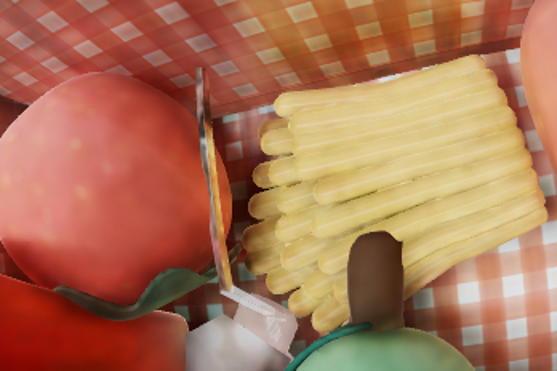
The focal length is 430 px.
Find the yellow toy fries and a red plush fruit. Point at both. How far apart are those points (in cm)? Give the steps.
Yellow toy fries: at (426, 186), depth ≈ 7.9 cm
Red plush fruit: at (104, 167), depth ≈ 6.8 cm
Gap in the image plane ≈ 5.7 cm
Depth gap = 7.9 - 6.8 = 1.1 cm
Total distance = √(gap in the image plane² + depth gap²) = √(5.7² + 1.1²) = 5.8 cm
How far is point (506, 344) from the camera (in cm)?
8.4
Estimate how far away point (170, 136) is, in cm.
7.9
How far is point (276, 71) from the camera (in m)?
0.095
